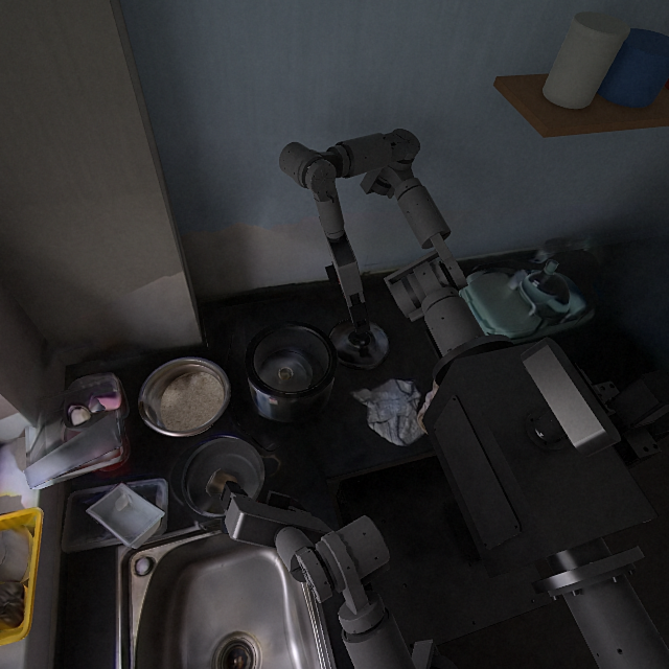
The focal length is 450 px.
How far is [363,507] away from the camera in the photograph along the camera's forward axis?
4.815 ft

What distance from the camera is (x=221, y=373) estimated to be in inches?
46.71

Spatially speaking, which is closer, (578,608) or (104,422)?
(578,608)

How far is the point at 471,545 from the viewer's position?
1.413 metres

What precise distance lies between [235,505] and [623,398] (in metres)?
0.670

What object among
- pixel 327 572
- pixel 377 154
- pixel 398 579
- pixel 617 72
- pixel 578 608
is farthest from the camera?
pixel 398 579

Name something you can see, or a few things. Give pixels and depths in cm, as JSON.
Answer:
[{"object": "canister", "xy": [568, 76], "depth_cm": 95.8}, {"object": "white plastic container", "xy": [144, 510], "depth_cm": 101.6}, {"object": "dish cloth", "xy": [399, 412], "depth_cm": 126.1}, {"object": "black pot", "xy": [292, 363], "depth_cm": 125.1}]

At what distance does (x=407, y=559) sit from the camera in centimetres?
138.7

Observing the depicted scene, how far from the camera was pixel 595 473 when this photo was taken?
67.8 cm

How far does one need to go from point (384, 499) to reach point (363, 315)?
27.62 inches

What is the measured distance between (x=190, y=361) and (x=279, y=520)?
23.49 inches

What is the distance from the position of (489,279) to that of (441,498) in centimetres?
74.6

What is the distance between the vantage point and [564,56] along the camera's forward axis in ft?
3.110

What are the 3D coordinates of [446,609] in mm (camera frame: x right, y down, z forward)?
(329, 806, 1317)

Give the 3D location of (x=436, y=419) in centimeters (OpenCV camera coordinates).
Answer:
(20.3, 17.0, 89.7)

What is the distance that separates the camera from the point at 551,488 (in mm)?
658

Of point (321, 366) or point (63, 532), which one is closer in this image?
point (63, 532)

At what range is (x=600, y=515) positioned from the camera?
2.102ft
